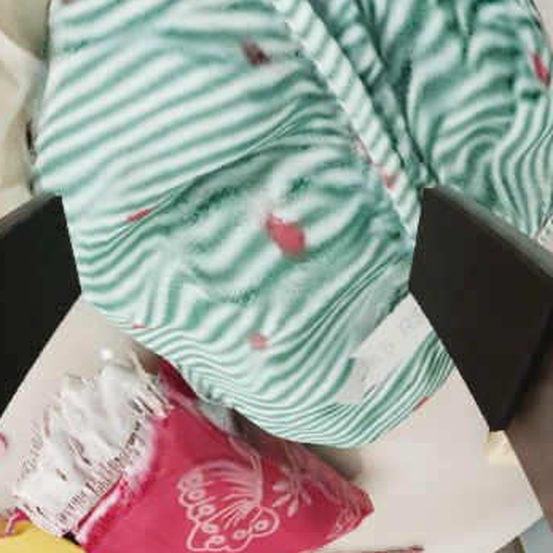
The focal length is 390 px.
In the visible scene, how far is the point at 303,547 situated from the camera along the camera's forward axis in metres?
0.221

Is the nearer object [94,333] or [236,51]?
[236,51]

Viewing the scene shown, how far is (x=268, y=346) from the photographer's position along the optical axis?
0.430ft

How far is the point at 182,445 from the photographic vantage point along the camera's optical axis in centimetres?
18.0

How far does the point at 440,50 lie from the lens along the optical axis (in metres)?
0.099

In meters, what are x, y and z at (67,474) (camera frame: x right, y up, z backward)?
(-0.111, -0.108, -0.174)

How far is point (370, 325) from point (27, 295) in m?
0.111

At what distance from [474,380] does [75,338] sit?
21.3 cm

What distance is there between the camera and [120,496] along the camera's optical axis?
17.1cm

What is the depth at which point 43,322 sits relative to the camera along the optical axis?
3.01 inches

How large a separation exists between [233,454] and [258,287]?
4.61 inches

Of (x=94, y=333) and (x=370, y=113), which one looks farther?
(x=94, y=333)

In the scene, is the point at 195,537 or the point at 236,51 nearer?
the point at 236,51

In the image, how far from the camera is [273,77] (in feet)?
0.301

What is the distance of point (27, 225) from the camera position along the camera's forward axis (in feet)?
0.231

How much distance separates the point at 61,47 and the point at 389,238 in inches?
4.56

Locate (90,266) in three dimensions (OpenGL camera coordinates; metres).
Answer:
(-0.068, 0.004, -0.133)

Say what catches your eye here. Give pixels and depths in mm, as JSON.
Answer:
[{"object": "red floral folded cloth", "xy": [235, 491], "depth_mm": 192}, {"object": "dusty pink hanger", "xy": [415, 550], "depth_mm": 372}, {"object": "green striped garment", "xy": [223, 228], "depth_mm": 121}]
